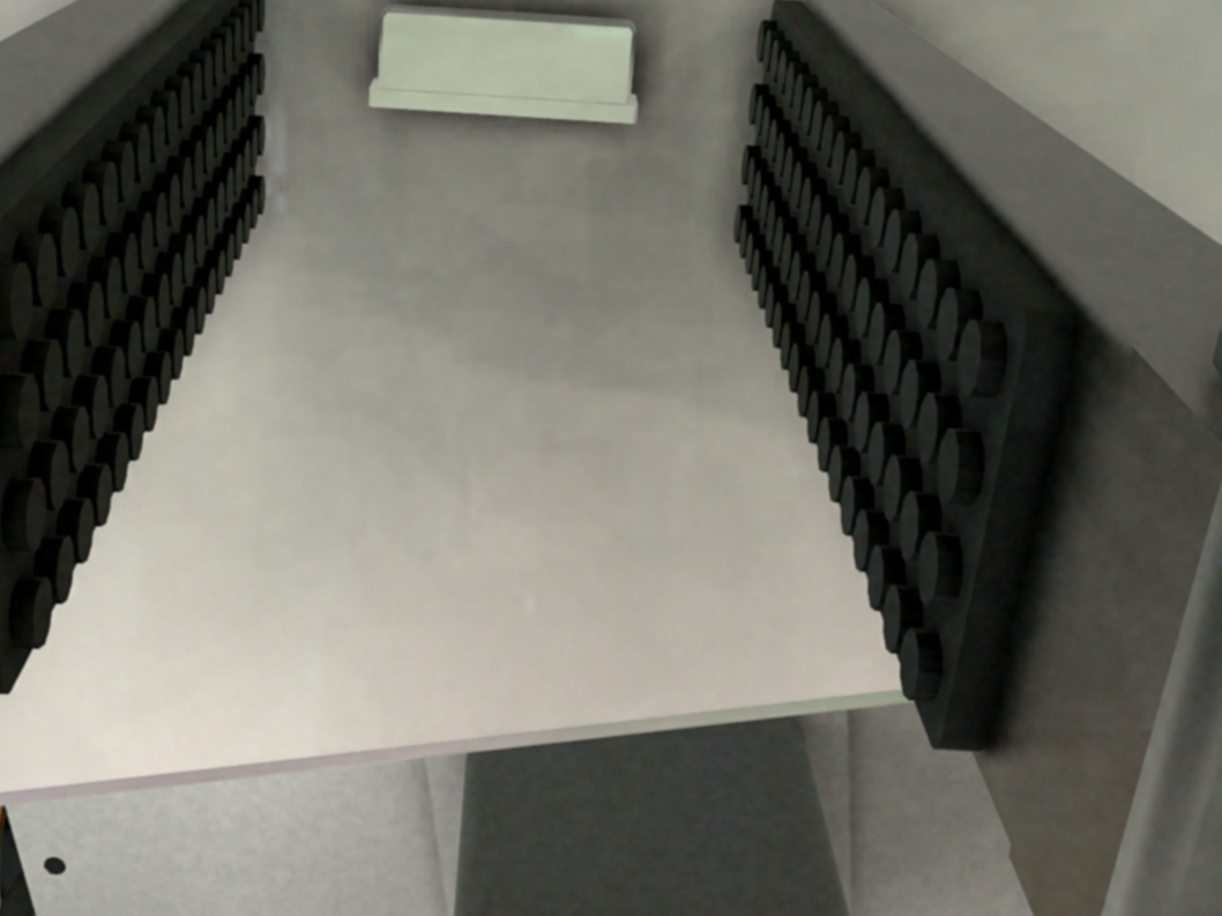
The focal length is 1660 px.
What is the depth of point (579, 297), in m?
0.152
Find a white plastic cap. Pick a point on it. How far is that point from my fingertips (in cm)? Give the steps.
Where the fingertips would meet: pixel (505, 112), depth ~ 13.2 cm
White plastic cap: pixel (482, 47), depth ~ 13.8 cm
Ahead = object depth - fingertip depth = 13.8 - 13.2 = 0.6 cm
Right of the fingertips ~ -0.2 cm
Down from the fingertips ~ -0.7 cm
Distance = sqrt(ahead**2 + right**2 + down**2) = sqrt(0.6**2 + (-0.2)**2 + (-0.7)**2) = 0.9 cm
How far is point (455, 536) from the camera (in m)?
0.163
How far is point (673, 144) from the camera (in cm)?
14.6
